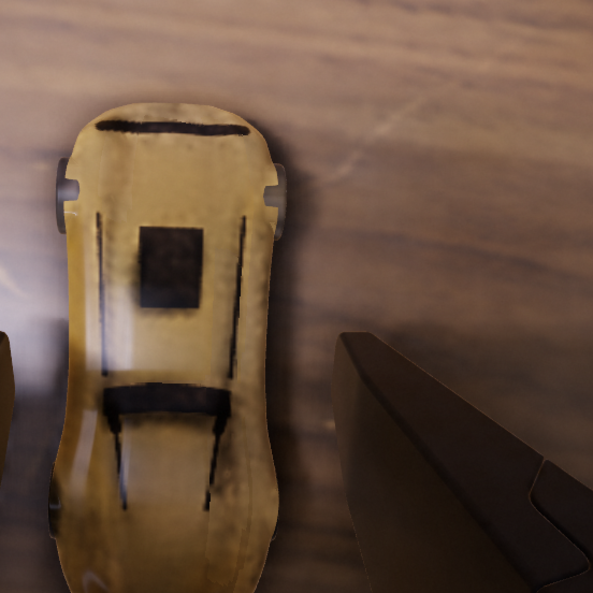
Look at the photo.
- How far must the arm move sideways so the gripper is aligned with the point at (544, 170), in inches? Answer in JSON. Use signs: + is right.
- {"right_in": 2.2}
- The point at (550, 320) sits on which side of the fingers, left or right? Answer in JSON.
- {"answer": "right"}
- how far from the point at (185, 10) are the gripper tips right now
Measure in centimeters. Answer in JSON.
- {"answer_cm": 5.4}
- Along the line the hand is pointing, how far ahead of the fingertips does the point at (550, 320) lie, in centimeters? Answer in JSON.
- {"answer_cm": 1.7}
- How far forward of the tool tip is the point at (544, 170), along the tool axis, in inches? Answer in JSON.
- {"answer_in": 1.1}
